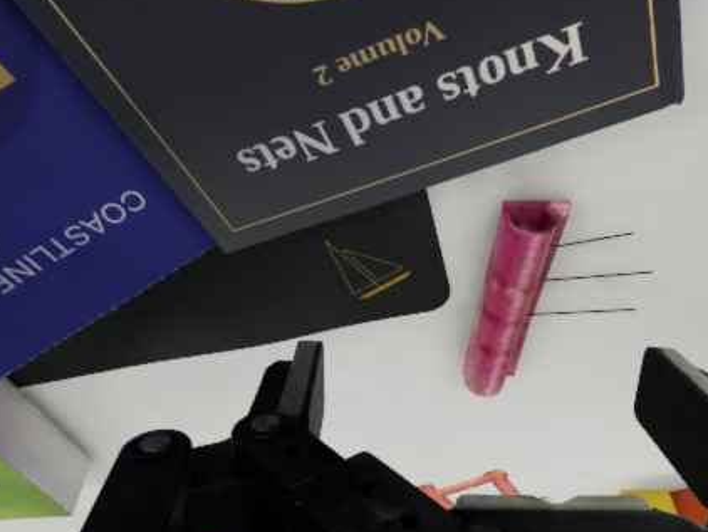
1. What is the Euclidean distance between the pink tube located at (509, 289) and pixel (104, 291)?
20.9 cm
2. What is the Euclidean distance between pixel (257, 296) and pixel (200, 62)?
18.5 cm
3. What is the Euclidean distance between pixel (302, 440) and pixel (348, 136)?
15.0 cm
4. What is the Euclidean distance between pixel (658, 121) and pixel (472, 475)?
38.5 cm
